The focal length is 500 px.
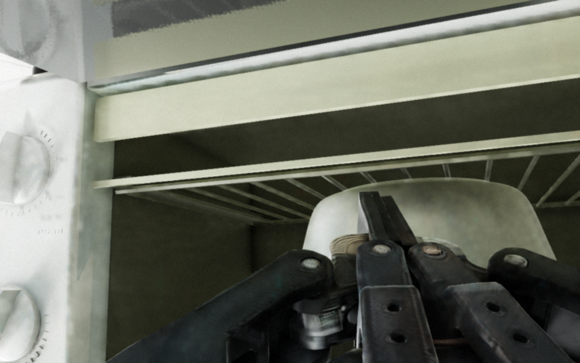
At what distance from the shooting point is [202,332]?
0.094m

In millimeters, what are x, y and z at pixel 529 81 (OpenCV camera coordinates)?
(90, -37, 189)

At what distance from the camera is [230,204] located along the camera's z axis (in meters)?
0.392

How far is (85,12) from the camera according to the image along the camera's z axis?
173 mm

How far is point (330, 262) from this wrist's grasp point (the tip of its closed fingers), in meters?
0.056

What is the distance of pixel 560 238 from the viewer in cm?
34.6

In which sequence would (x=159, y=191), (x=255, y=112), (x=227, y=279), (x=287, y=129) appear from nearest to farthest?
1. (x=255, y=112)
2. (x=159, y=191)
3. (x=287, y=129)
4. (x=227, y=279)

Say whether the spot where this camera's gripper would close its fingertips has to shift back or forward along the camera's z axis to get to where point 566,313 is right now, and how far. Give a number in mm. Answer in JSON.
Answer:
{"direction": "back", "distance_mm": 55}

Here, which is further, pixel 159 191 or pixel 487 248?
pixel 159 191

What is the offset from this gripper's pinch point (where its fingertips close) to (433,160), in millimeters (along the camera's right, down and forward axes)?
(31, -22, 39)

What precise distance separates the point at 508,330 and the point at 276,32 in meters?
0.144

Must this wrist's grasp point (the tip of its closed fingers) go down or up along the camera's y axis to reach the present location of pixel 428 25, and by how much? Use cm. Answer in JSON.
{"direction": "up", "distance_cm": 7.5}

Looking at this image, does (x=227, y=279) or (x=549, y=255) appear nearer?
(x=549, y=255)

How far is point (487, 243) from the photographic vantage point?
0.213 m

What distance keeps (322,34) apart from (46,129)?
0.481 ft

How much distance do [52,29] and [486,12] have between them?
0.530 feet

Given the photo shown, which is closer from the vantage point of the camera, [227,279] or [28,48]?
[28,48]

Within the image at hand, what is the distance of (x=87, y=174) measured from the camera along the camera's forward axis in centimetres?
24.8

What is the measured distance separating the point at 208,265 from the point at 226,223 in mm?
43

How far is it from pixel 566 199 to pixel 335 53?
0.225 metres

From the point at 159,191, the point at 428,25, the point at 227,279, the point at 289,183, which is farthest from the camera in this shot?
the point at 289,183

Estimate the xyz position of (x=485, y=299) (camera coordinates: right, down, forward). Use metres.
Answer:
(0.038, 0.023, 0.098)

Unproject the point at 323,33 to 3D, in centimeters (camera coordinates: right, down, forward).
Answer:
(1.3, -5.9, 20.0)

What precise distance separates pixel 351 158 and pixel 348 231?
0.042 meters

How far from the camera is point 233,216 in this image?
0.386 m

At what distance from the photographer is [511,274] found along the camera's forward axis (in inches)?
4.51

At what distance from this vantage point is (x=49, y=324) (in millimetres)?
232
